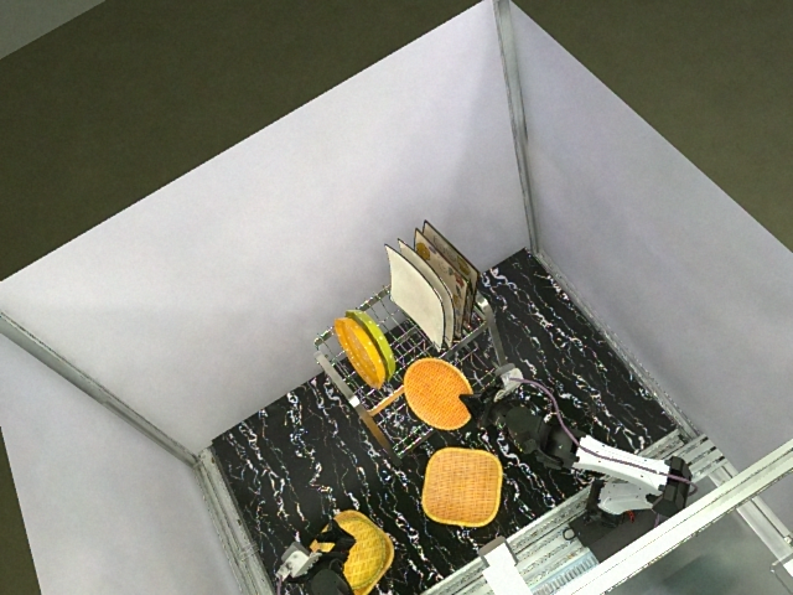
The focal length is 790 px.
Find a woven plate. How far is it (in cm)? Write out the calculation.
Position in the image: (461, 492)
Opposite edges: (457, 524), (467, 448)
Size in the image = √((467 − 457)² + (524 − 448)²) = 77 px
Real size ≈ 19.9 cm
Depth = focal length × real size ÷ size in the image = 790 × 19.9 ÷ 77 = 204.2 cm
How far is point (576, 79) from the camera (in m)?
1.56
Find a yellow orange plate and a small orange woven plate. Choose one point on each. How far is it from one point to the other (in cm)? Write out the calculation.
Yellow orange plate: at (356, 347), depth ≈ 193.3 cm
Small orange woven plate: at (429, 383), depth ≈ 181.7 cm
Gap in the image plane ≈ 18.9 cm
Depth gap = 193.3 − 181.7 = 11.6 cm
Total distance = √(gap in the image plane² + depth gap²) = √(18.9² + 11.6²) = 22.2 cm
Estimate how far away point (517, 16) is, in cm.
165.2
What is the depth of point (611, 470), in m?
1.58
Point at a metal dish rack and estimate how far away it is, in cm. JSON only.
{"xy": [369, 413], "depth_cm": 186.3}
